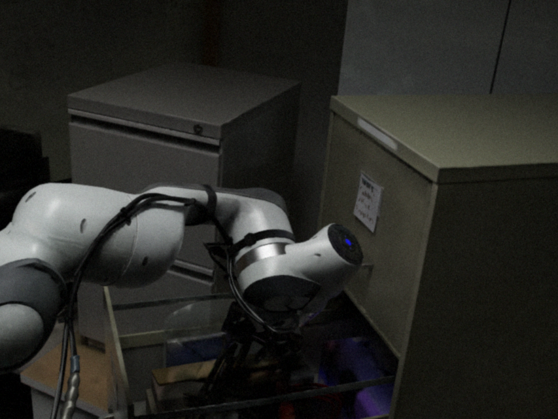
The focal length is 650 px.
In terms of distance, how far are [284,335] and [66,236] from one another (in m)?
0.49

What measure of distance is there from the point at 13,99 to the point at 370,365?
189.7cm

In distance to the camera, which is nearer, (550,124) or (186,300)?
(550,124)

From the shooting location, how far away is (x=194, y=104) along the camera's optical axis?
1437 millimetres

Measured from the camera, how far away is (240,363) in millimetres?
1268

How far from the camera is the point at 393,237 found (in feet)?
3.47

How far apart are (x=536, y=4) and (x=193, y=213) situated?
1.02 metres

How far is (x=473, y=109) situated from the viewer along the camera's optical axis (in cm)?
123.1

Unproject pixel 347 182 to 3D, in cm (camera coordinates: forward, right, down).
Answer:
(120.8, 12.5, -4.9)

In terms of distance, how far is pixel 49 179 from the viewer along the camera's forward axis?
8.278 ft

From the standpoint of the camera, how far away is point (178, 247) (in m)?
0.77

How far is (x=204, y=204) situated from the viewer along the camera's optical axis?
87.5cm

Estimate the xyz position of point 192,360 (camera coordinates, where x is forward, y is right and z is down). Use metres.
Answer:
(1.307, -0.173, 0.302)

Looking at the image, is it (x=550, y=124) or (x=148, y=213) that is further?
(x=550, y=124)

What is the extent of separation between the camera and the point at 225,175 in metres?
1.40

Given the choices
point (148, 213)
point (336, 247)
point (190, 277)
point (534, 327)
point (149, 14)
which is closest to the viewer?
point (148, 213)

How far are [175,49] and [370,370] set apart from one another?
1344mm
